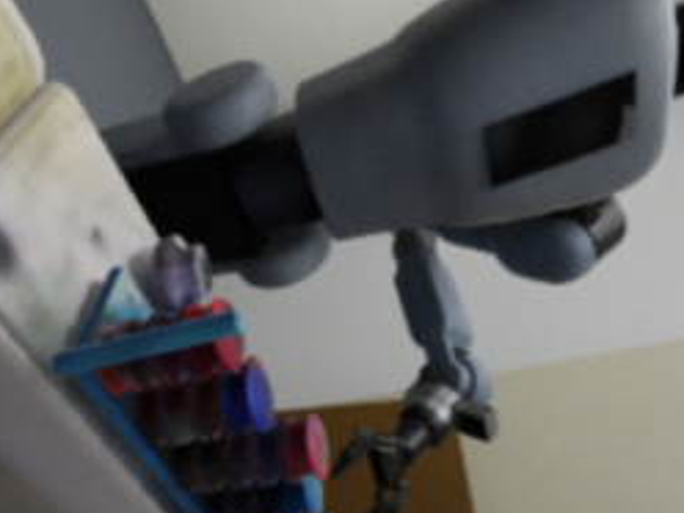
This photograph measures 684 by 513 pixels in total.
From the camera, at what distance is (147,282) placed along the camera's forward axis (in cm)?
20.5

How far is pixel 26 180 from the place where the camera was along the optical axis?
0.498 ft

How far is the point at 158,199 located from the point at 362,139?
0.275 meters

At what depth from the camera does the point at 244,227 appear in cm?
74.4

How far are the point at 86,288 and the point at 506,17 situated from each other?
551mm

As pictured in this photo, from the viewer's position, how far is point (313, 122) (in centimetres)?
66.0

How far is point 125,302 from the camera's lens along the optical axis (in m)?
0.168

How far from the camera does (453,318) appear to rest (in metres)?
0.943

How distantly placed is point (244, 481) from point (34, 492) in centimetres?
6.8

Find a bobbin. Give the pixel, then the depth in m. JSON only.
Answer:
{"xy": [304, 459], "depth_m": 0.162}

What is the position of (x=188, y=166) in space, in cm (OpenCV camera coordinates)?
(-18.7, -10.6, 70.2)

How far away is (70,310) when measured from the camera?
15.4 centimetres

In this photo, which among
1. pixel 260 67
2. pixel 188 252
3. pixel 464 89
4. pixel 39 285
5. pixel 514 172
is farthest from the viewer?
pixel 260 67

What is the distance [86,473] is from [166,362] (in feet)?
0.172

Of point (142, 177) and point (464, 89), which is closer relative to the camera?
point (464, 89)

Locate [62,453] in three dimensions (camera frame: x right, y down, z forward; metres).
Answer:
(-0.081, 0.057, 0.155)

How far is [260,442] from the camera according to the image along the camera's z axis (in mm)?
166

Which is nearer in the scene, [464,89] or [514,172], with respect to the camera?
[464,89]
